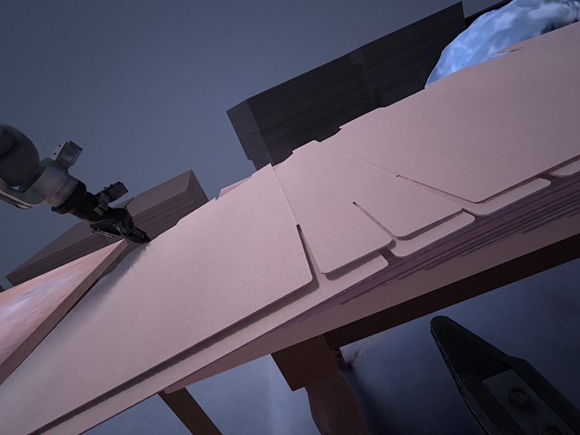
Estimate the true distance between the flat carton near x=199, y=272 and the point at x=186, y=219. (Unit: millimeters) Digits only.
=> 284
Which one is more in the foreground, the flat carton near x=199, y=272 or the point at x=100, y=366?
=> point at x=100, y=366
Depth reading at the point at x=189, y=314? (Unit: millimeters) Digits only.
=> 217
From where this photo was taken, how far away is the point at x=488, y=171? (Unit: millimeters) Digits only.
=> 196
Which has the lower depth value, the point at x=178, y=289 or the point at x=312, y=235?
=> point at x=312, y=235
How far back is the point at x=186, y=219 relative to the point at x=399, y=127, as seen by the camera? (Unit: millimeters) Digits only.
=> 163
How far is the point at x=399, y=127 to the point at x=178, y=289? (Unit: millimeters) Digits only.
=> 326
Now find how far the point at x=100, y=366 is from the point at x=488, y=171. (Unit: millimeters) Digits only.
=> 319
